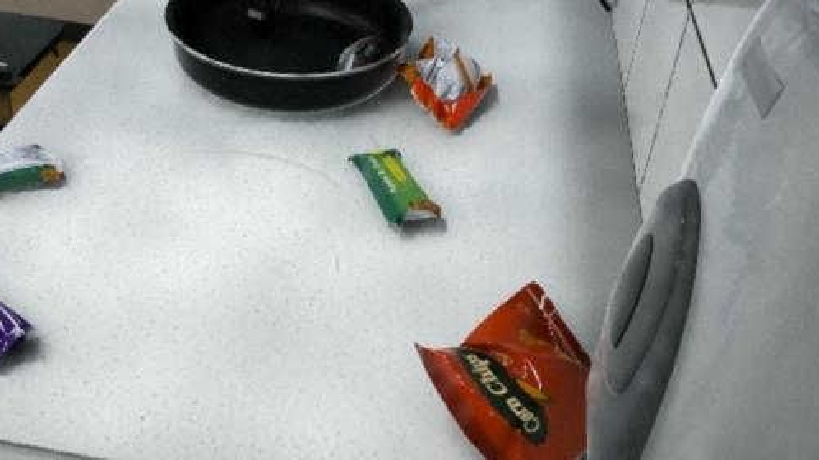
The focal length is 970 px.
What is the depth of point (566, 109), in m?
1.077
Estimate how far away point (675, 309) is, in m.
0.363
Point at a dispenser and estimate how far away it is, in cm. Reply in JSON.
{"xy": [643, 354], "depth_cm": 37.6}
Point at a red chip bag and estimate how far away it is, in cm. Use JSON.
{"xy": [522, 403], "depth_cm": 64.5}
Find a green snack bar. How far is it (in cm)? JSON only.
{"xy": [387, 183], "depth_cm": 88.9}
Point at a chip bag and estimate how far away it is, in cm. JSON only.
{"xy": [433, 79], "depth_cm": 102.7}
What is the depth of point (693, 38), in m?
0.811
